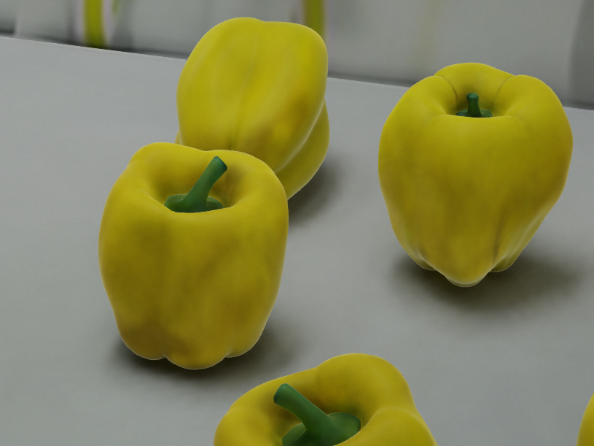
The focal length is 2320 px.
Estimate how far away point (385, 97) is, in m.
1.144
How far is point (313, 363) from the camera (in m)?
0.915
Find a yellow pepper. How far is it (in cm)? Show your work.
Location: (208, 215)
Endpoints: (177, 365), (203, 151)
Size in pixels = √((203 − 177)² + (365 − 151)²) = 216 px
Actual size ≈ 8.5 cm
Depth = focal length × actual size / size in pixels = 2320 × 8.5 / 216 = 91.3 cm
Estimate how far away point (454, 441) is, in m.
0.862
